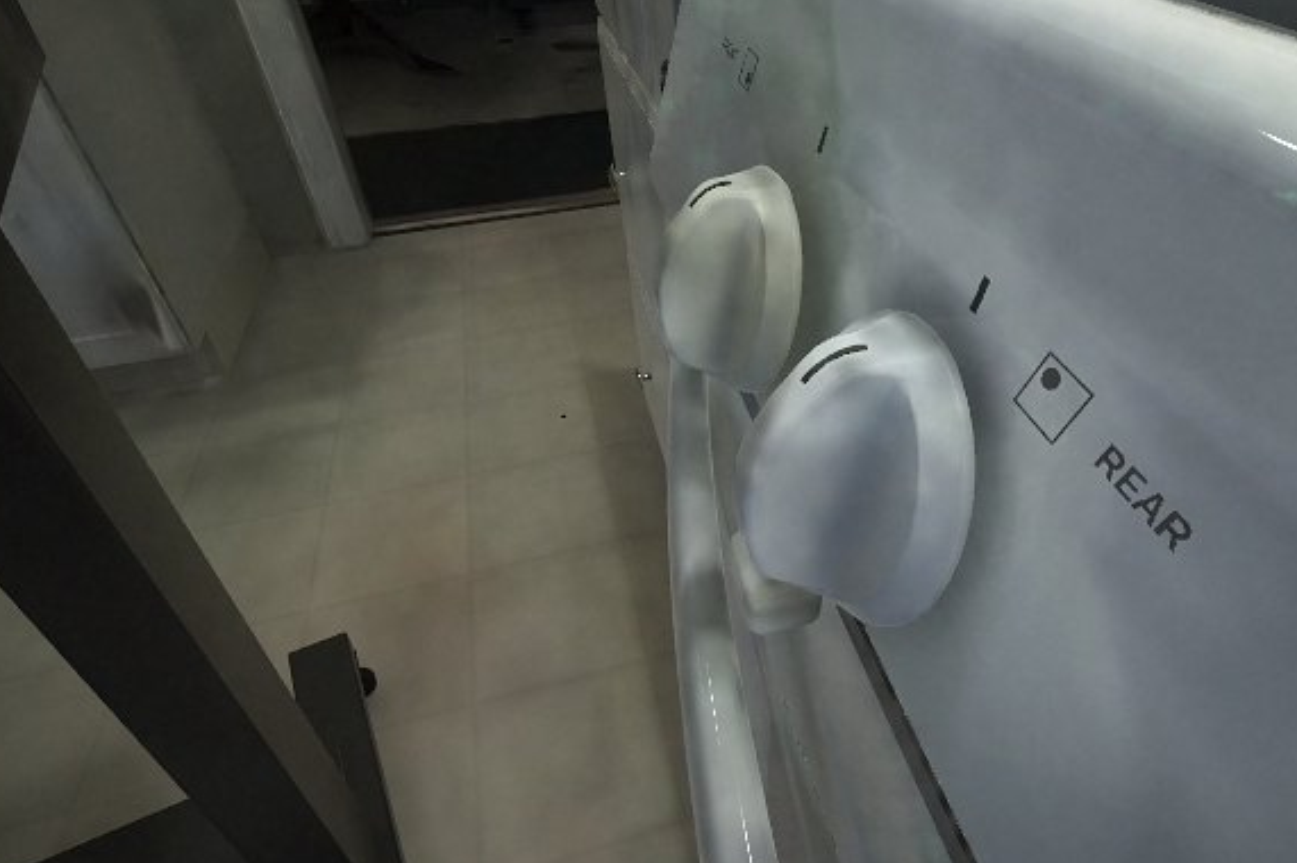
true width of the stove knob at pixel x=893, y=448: 3.7 centimetres
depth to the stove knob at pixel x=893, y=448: 12.5 centimetres
